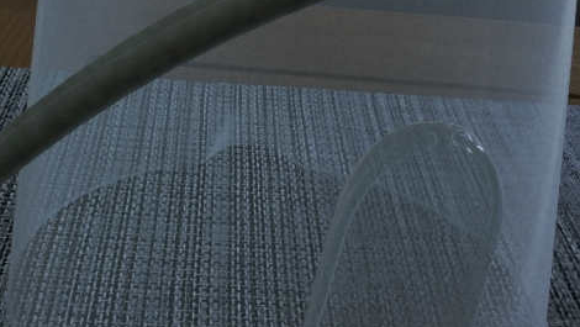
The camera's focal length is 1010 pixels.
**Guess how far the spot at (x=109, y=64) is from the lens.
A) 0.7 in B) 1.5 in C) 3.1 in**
C

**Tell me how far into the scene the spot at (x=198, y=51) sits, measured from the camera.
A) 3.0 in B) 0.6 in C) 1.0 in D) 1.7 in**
A

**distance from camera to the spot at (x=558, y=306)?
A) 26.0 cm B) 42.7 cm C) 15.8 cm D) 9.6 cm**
A

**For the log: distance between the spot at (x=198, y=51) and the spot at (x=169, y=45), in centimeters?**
0.2 cm

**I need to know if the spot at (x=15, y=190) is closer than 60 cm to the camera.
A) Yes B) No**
A

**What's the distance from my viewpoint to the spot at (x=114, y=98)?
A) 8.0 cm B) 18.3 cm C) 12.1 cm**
A

